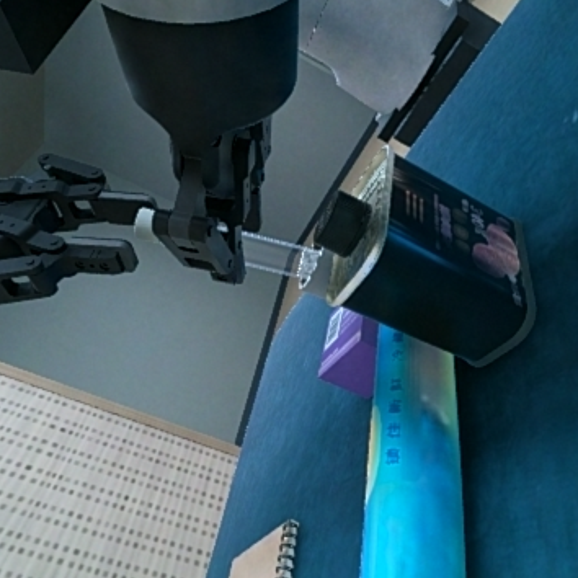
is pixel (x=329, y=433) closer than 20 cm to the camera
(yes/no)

No

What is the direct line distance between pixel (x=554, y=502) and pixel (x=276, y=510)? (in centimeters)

33.8

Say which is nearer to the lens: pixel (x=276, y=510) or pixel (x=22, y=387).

pixel (x=276, y=510)

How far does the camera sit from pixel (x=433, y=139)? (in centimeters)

49.1

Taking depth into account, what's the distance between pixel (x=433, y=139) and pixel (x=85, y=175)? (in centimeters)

33.0

